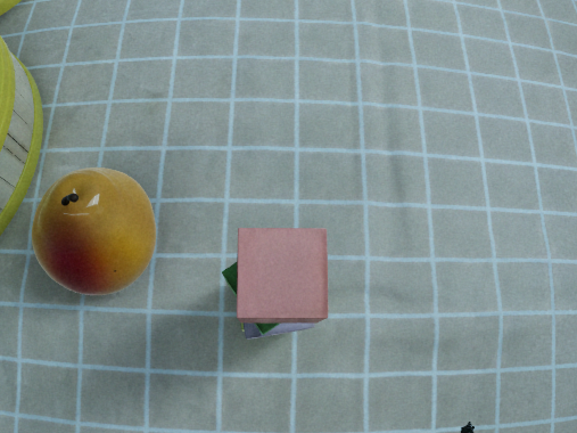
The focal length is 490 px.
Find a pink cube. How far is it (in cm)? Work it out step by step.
Position in the image: (294, 276)
Opposite edges: (282, 228), (282, 323)
Size in pixels = 323 - 228 = 95 px
True size ~ 3.8 cm
Distance = focal length * true size / size in pixels = 490 * 3.8 / 95 = 19.6 cm
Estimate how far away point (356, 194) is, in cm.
32.9
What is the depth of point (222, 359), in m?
0.307
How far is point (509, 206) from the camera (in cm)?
33.1
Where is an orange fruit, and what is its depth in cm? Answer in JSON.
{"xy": [96, 226], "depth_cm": 24.5}
